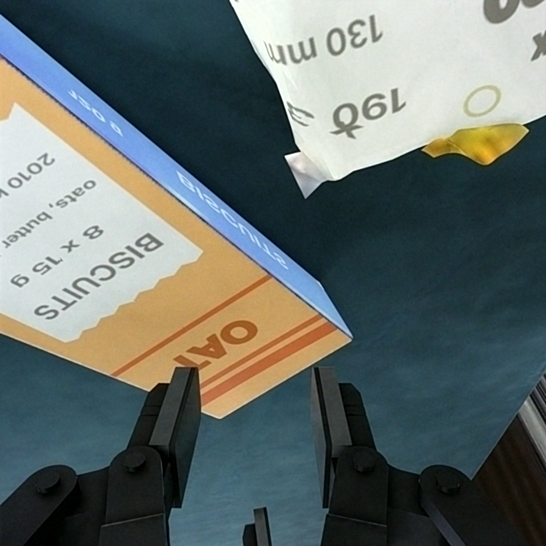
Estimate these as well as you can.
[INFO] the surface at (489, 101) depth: 14.1 centimeters
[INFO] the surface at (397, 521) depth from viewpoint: 11.5 centimeters
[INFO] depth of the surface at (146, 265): 18.3 centimeters
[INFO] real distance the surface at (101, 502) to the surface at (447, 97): 13.6 centimeters
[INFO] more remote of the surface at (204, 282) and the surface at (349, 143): The surface at (204, 282)
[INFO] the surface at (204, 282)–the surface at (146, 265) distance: 2.4 centimeters
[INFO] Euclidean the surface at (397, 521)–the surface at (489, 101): 11.3 centimeters
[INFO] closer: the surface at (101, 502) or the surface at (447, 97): The surface at (101, 502)
